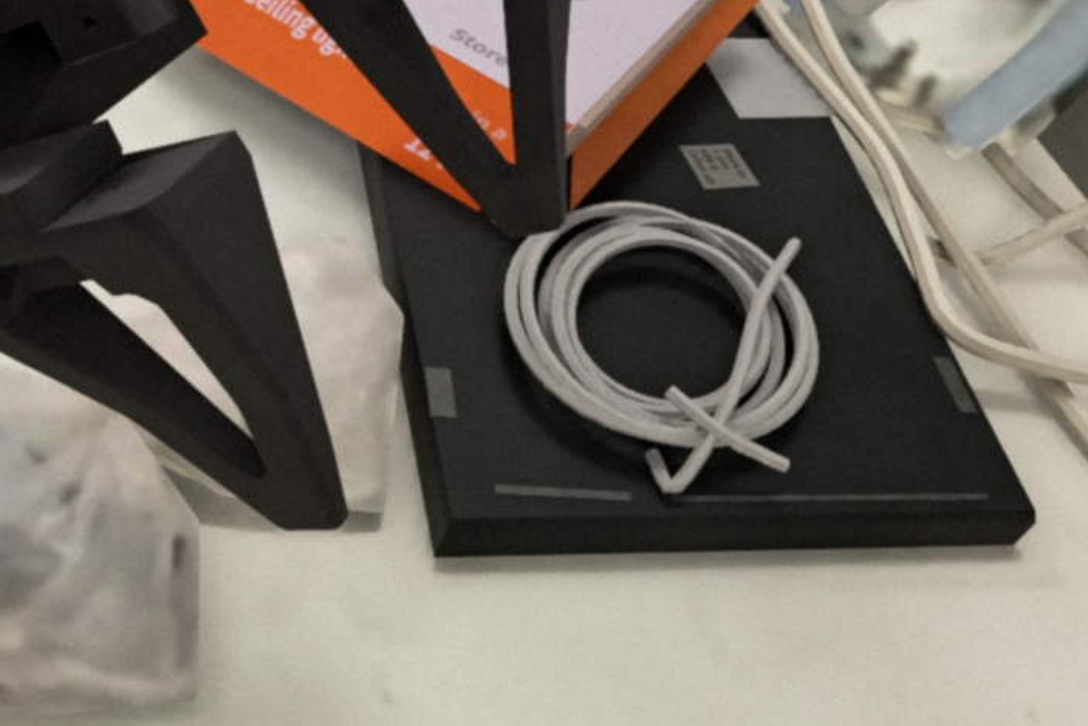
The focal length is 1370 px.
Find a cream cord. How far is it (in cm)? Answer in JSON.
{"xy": [861, 119], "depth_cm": 56.3}
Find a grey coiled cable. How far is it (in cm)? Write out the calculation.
Position in the image: (636, 223)
Endpoints: (506, 313), (812, 383)
Span in pixels = √((812 - 506)² + (383 - 313)²) = 314 px
Actual span ≈ 10.3 cm
Depth = focal length × actual span / span in pixels = 1370 × 10.3 / 314 = 44.9 cm
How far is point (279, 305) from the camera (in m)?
0.20
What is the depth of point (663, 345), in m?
0.46
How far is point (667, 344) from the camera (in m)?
0.46
